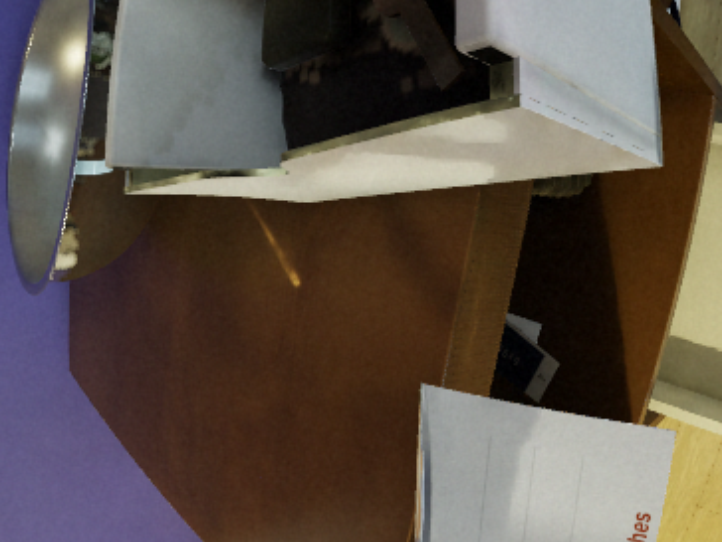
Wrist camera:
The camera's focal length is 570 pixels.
Find the depth of the small dark box @ (286, 30). 0.179 metres
What is the distance between the small dark box @ (286, 30) and point (717, 463), measured point to point? 1.681 metres
i need the depth for point (36, 141) 0.365 metres
hey which is further back, point (354, 459) or point (76, 50) point (76, 50)
Tell me how far into the scene point (308, 306) sits, measured from the camera. 0.230 metres
Let me check the distance from point (308, 306) to point (76, 50). 0.273 metres
